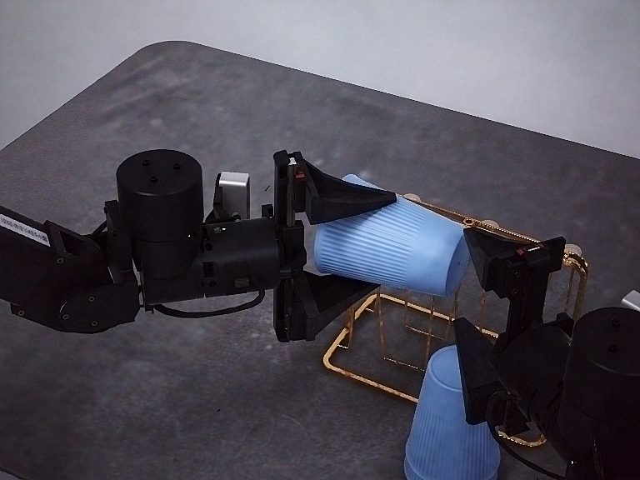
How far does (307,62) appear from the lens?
1.600 meters

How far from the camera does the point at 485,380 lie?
0.848m

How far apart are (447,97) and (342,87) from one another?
148 millimetres

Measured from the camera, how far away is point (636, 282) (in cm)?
123.2

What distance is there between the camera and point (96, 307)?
82.3 centimetres

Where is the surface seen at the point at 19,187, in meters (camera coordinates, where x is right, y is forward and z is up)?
(-0.364, 1.369, 0.063)

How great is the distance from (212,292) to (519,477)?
1.142ft

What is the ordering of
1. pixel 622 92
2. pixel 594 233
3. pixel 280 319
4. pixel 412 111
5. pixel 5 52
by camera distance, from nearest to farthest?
pixel 280 319 → pixel 594 233 → pixel 622 92 → pixel 412 111 → pixel 5 52

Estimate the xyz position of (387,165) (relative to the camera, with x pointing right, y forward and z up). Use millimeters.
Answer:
(85, 1412, 93)

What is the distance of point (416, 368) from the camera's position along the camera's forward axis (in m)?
1.112

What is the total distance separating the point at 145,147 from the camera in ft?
4.735

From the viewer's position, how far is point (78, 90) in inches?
72.43

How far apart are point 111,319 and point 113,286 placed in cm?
2.9

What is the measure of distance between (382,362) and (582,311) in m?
0.230

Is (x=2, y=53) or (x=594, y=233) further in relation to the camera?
(x=2, y=53)

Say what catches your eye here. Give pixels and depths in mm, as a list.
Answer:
- gold cup rack [348,326]: 1158 mm

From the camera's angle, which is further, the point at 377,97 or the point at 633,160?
the point at 377,97

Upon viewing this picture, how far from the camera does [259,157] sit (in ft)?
4.679
